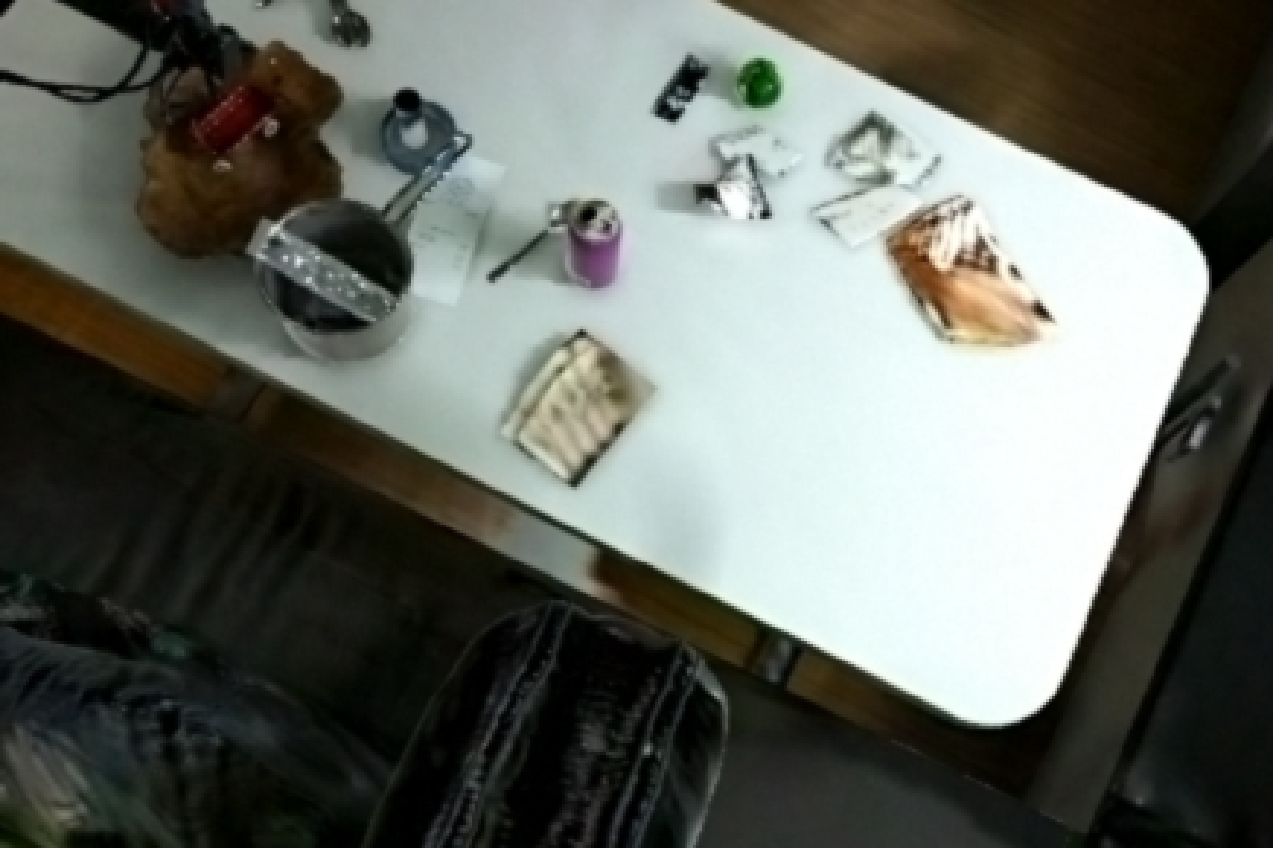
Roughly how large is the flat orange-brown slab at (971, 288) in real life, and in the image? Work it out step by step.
Physical span: about 21.5 cm
Opposite edges: (920, 213), (1010, 346)
Apparent span = sqrt((1010 - 920)^2 + (346 - 213)^2) = 161 px
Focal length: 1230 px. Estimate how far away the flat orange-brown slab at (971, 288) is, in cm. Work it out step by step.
Depth = focal length * physical span / apparent span = 1230 * 21.5 / 161 = 164.3 cm
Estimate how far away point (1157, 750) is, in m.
1.71
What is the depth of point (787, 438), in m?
1.53
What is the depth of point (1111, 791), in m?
1.71
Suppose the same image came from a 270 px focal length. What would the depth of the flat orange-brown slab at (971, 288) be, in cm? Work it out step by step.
Depth = focal length * physical span / apparent span = 270 * 21.5 / 161 = 36.1 cm
